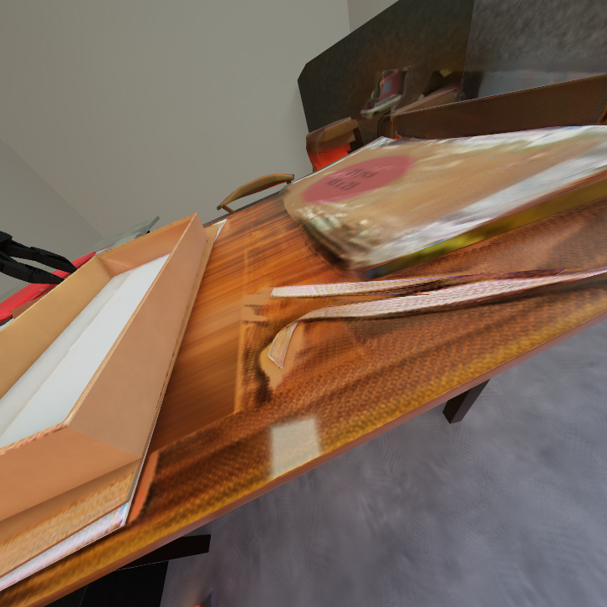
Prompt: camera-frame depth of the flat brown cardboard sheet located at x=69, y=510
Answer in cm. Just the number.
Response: 13.5

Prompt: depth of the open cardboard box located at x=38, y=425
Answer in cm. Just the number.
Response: 20.1

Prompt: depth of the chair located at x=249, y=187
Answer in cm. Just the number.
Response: 114.0

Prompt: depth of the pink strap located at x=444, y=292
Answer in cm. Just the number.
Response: 17.6

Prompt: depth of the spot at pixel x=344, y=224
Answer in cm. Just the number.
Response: 31.0

